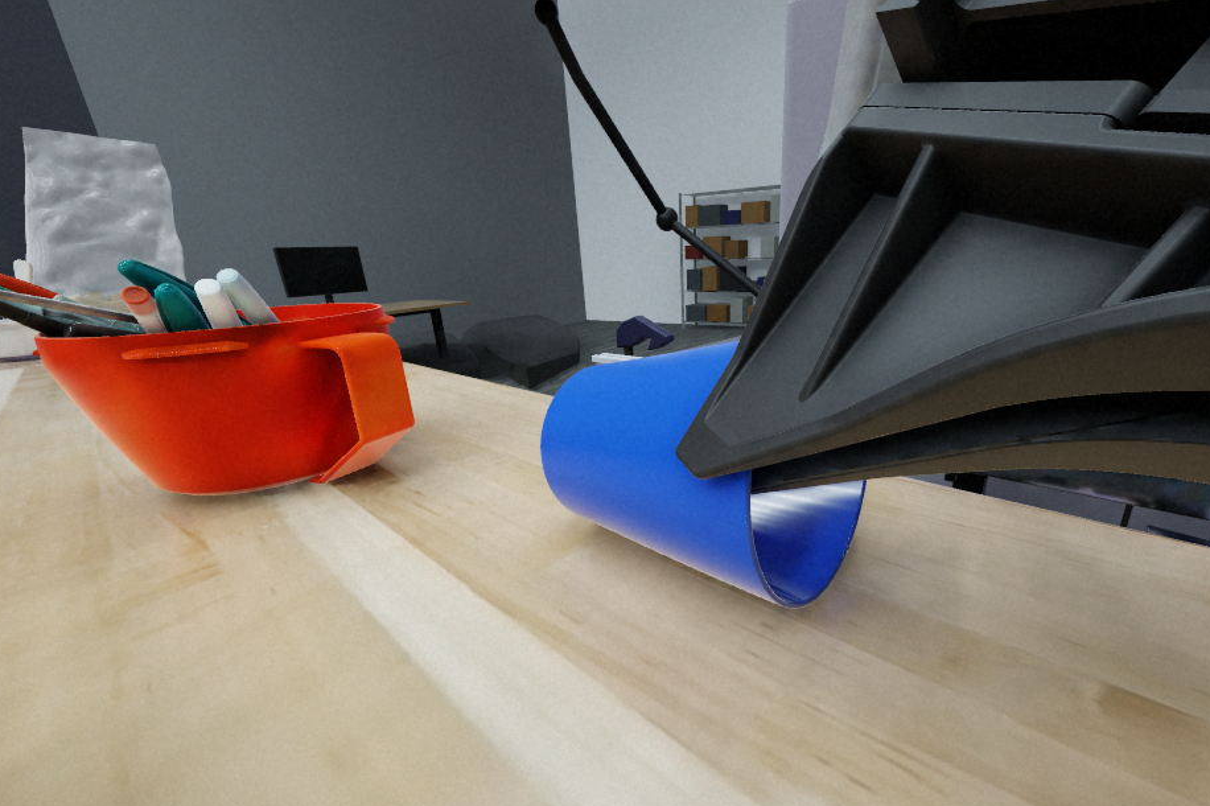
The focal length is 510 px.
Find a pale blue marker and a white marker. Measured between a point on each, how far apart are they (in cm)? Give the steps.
Pale blue marker: at (256, 317), depth ≈ 22.0 cm
White marker: at (227, 319), depth ≈ 21.3 cm
Difference in the image plane ≈ 0.7 cm
Depth difference = 22.0 - 21.3 = 0.7 cm
Straight-line distance = √(difference in the image plane² + depth difference²) = √(0.7² + 0.7²) = 1.0 cm
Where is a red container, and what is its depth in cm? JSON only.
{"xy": [309, 397], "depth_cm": 24.3}
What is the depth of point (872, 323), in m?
0.10
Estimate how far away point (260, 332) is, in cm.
22.1
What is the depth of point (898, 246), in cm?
9.4
